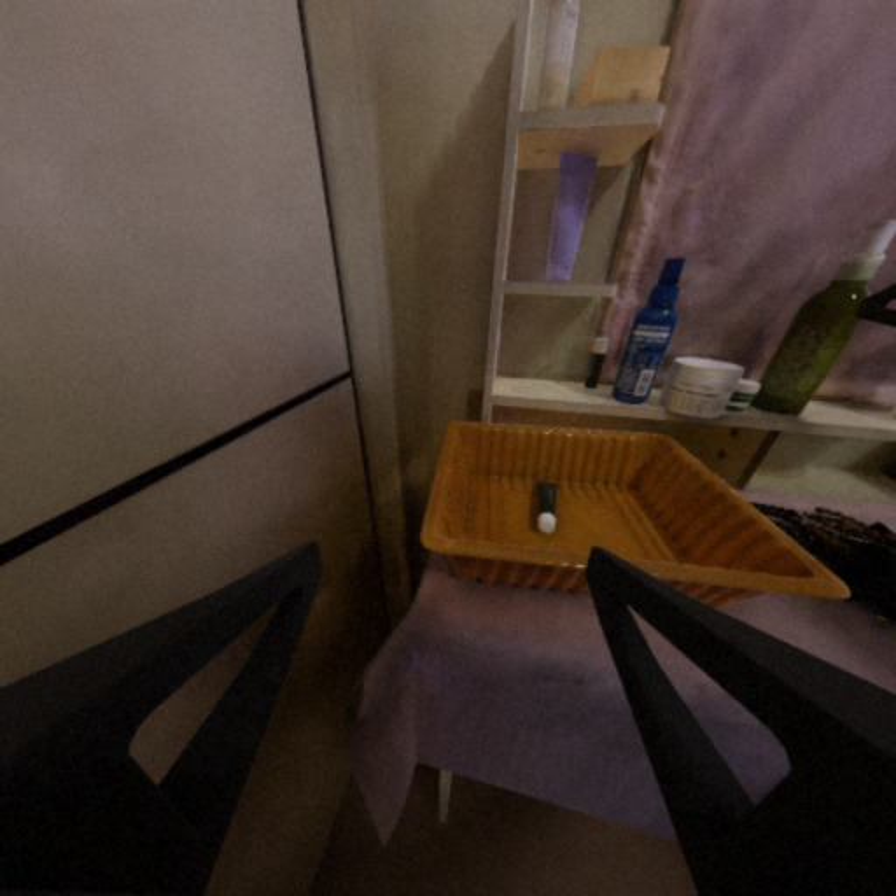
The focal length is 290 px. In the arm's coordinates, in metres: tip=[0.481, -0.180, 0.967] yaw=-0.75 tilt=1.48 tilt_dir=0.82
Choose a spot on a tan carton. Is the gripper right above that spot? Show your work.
Tan carton: pixel (615, 70)
Going straight down, the gripper lands at: (438, 886)
Error right in the picture ≈ 0.125 m
Error up in the picture ≈ 0.289 m
Picture right, in the arm's axes = (cos(yaw), sin(yaw)) = (cos(-0.75), sin(-0.75)) = (0.732, -0.682)
Picture up, in the arm's axes = (-sin(yaw), cos(yaw)) = (0.682, 0.732)
Move = error right * picture right + error up * picture up = 0.125 * (0.732, -0.682) + 0.289 * (0.682, 0.732) = (0.289, 0.126) m
New position = tip + move = (0.481, -0.180) + (0.289, 0.126) = (0.770, -0.054) m
Length of the move = sqrt(0.289^2 + 0.126^2) = 0.315 m
Lined up (within 0.02 m)? 0.315 >= 0.02, so no
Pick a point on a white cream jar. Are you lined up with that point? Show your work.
White cream jar: pixel (700, 396)
Going straight down, the gripper lands at: (438, 886)
Error right in the picture ≈ 0.263 m
Error up in the picture ≈ 0.228 m
Picture right, in the arm's axes = (cos(yaw), sin(yaw)) = (cos(-0.75), sin(-0.75)) = (0.732, -0.682)
Picture up, in the arm's axes = (-sin(yaw), cos(yaw)) = (0.682, 0.732)
Move = error right * picture right + error up * picture up = 0.263 * (0.732, -0.682) + 0.228 * (0.682, 0.732) = (0.348, -0.012) m
New position = tip + move = (0.481, -0.180) + (0.348, -0.012) = (0.829, -0.192) m
Length of the move = sqrt(0.348^2 + (-0.012)^2) = 0.348 m
Lined up (within 0.02 m)? 0.348 >= 0.02, so no
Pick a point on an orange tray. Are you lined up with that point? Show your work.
Orange tray: pixel (492, 513)
Going straight down, the gripper lands at: (438, 886)
Error right in the picture ≈ 0.046 m
Error up in the picture ≈ 0.166 m
Picture right, in the arm's axes = (cos(yaw), sin(yaw)) = (cos(-0.75), sin(-0.75)) = (0.732, -0.682)
Picture up, in the arm's axes = (-sin(yaw), cos(yaw)) = (0.682, 0.732)
Move = error right * picture right + error up * picture up = 0.046 * (0.732, -0.682) + 0.166 * (0.682, 0.732) = (0.147, 0.090) m
New position = tip + move = (0.481, -0.180) + (0.147, 0.090) = (0.628, -0.090) m
Length of the move = sqrt(0.147^2 + 0.090^2) = 0.172 m
Lined up (within 0.02 m)? 0.172 >= 0.02, so no
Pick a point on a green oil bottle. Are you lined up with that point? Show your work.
Green oil bottle: pixel (818, 331)
Going straight down, the gripper lands at: (438, 886)
Error right in the picture ≈ 0.362 m
Error up in the picture ≈ 0.243 m
Picture right, in the arm's axes = (cos(yaw), sin(yaw)) = (cos(-0.75), sin(-0.75)) = (0.732, -0.682)
Picture up, in the arm's axes = (-sin(yaw), cos(yaw)) = (0.682, 0.732)
Move = error right * picture right + error up * picture up = 0.362 * (0.732, -0.682) + 0.243 * (0.682, 0.732) = (0.431, -0.069) m
New position = tip + move = (0.481, -0.180) + (0.431, -0.069) = (0.912, -0.249) m
Length of the move = sqrt(0.431^2 + (-0.069)^2) = 0.436 m
Lined up (within 0.02 m)? 0.436 >= 0.02, so no
